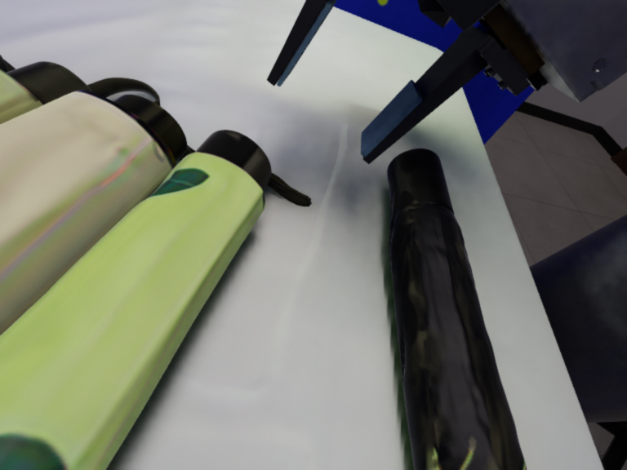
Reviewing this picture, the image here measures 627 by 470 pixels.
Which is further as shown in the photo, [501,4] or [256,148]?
[256,148]

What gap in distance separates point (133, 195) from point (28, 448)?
0.332 ft

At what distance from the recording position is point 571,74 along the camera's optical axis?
4.54 inches

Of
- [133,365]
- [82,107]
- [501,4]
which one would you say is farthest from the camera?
[82,107]

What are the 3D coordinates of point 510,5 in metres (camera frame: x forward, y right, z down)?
(0.104, 0.070, -0.081)

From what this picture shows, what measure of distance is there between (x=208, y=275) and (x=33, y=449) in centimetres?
6.6

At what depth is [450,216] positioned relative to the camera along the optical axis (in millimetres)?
182

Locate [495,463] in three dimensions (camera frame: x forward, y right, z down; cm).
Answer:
(11.1, 6.8, 8.6)

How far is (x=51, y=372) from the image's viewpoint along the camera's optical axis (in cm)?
8.0

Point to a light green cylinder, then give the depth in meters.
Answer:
(94, 358), 0.085 meters

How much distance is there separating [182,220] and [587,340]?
0.313 metres

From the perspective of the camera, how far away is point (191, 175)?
0.136m

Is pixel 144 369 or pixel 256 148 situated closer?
pixel 144 369

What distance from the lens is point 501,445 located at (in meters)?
0.115

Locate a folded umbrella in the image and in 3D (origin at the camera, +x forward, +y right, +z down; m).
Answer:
[435, 268], at (0.158, 0.065, 0.018)

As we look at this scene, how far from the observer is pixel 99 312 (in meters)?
0.090

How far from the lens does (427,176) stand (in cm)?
19.7

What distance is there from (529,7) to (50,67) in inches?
9.08

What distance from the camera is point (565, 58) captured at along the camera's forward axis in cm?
11.2
